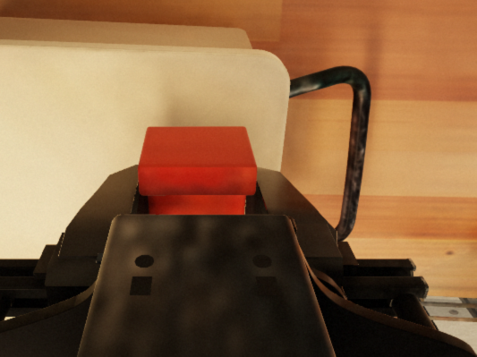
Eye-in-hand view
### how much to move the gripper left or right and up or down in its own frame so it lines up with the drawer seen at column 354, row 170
Right 8.1cm, down 3.6cm.

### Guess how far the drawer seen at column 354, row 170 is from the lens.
23.5cm.

